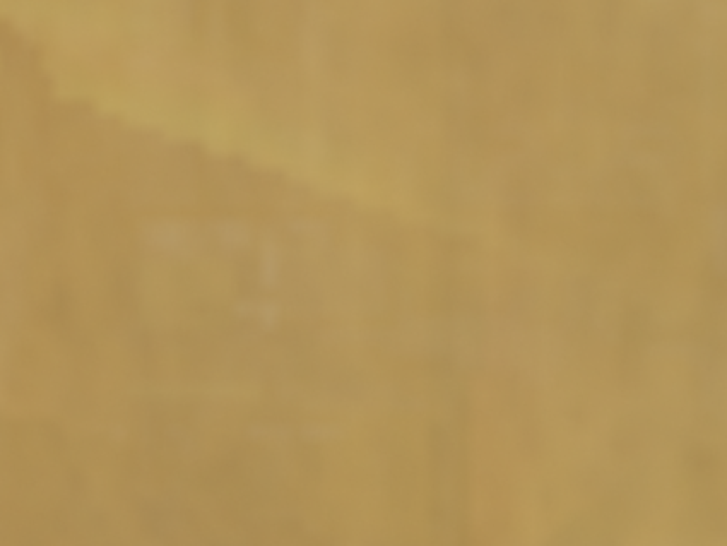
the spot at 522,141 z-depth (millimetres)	659
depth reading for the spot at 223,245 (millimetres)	717
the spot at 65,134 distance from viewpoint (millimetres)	712
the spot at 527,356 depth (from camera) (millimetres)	703
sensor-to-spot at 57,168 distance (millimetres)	721
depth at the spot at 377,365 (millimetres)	725
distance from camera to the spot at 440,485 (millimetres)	745
